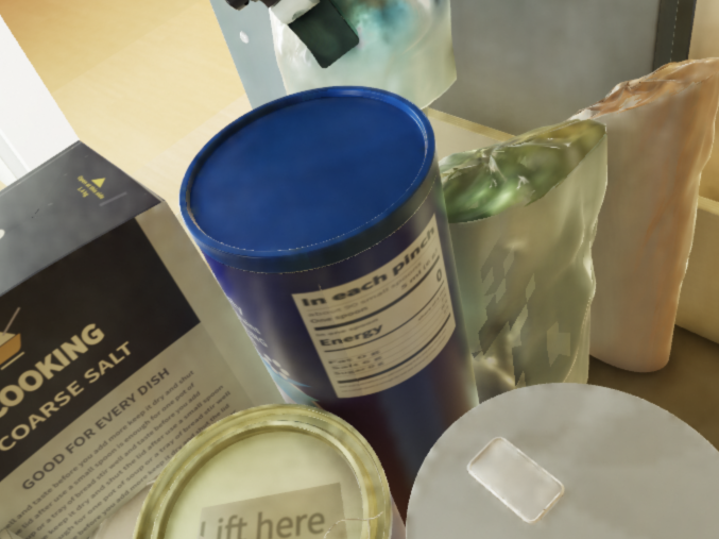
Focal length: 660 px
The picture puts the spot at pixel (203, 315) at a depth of 269 mm.
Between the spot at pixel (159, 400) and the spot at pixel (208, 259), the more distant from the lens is the spot at pixel (159, 400).
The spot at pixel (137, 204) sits 235 mm from the camera.
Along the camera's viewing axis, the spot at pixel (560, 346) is 271 mm out.
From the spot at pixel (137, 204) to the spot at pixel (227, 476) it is 100 mm.
